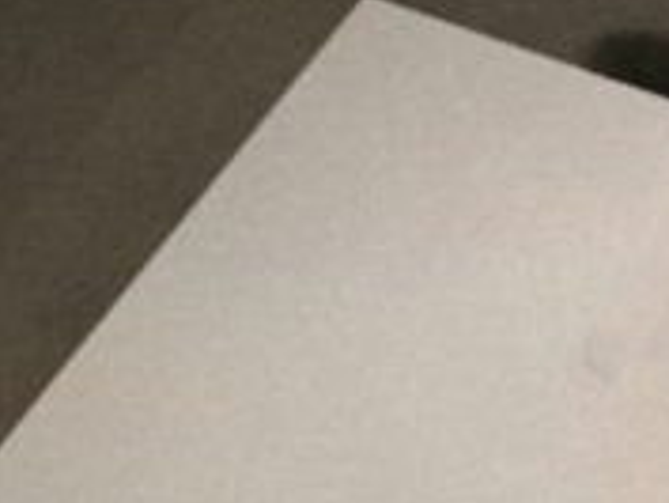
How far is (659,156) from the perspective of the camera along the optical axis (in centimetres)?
108.5

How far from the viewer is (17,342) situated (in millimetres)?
2067

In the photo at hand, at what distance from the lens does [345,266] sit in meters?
1.09

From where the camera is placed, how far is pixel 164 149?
2237 mm

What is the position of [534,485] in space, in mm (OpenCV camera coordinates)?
(152, 178, 938)

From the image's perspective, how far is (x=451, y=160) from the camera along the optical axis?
112.9 cm

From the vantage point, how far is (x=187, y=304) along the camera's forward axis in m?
1.10

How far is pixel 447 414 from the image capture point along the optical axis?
987mm

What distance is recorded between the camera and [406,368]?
1018 mm

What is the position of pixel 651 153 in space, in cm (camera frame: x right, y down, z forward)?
(28.1, -8.7, 108.9)

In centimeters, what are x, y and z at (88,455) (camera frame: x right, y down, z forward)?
(-19.5, 16.4, 103.5)

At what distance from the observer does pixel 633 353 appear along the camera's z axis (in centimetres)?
98.2
